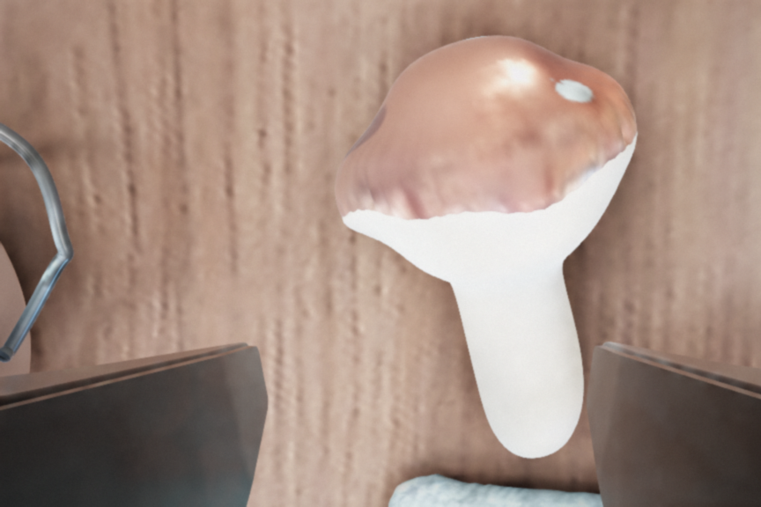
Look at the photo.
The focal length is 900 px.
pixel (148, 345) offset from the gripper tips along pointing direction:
5.3 cm.
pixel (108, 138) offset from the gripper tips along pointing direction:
7.2 cm.
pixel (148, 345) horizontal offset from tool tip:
Left 6.2 cm.
